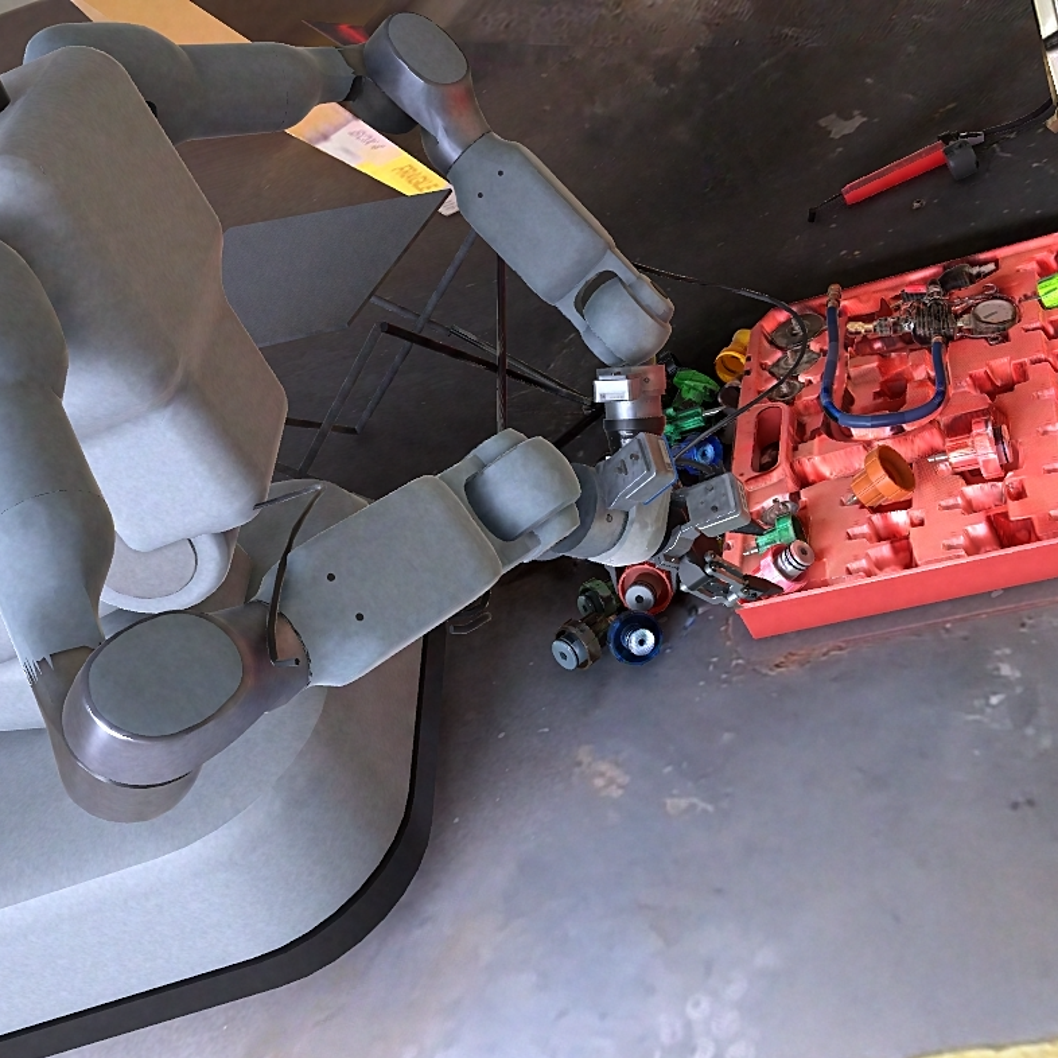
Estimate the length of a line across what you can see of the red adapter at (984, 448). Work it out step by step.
Real span: about 6.9 cm
Opposite edges: (952, 436), (1013, 459)
Apparent span = sqrt((1013 - 952)^2 + (459 - 436)^2) = 65 px
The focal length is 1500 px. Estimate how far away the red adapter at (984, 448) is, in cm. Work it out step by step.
Distance from the camera = focal length * real span / apparent span = 1500 * 6.9 / 65 = 159.2 cm
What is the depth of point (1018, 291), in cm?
181.3
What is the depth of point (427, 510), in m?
1.082
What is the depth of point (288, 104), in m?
1.496
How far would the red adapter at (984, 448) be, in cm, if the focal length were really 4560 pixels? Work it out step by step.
Distance from the camera = focal length * real span / apparent span = 4560 * 6.9 / 65 = 484.1 cm
